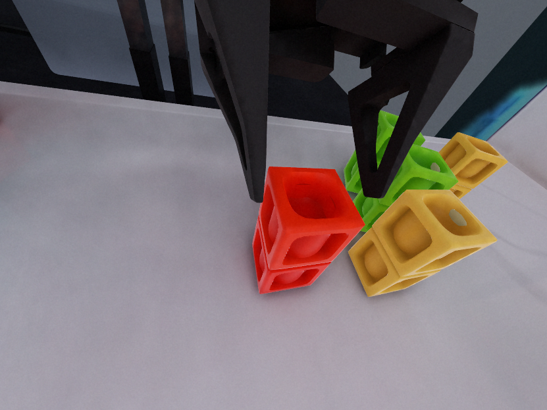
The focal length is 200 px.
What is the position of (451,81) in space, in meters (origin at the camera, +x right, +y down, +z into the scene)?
(0.082, -0.057, 0.087)

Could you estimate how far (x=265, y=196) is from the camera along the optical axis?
125mm

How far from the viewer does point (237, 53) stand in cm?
6.4

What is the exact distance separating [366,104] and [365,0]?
6.3 centimetres

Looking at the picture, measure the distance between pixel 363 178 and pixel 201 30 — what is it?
0.108 metres

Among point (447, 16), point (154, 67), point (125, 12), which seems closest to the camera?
point (447, 16)

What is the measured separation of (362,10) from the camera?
0.245 feet

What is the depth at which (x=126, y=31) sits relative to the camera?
579 millimetres

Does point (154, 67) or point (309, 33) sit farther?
point (154, 67)

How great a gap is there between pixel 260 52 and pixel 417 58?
0.258ft

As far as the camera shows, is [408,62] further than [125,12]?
No

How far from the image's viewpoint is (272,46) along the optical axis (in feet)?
0.345

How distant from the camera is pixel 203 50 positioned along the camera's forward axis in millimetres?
98

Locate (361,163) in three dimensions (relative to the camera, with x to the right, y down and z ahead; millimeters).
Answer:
(57, -26, 125)

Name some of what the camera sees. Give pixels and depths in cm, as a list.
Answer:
- orange-red cube (309, 224): 9.2 cm
- yellow cube (424, 235): 11.9 cm

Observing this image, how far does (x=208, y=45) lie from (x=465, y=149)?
0.273m

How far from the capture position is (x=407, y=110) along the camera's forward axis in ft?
0.310

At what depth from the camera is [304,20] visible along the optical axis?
0.110 metres
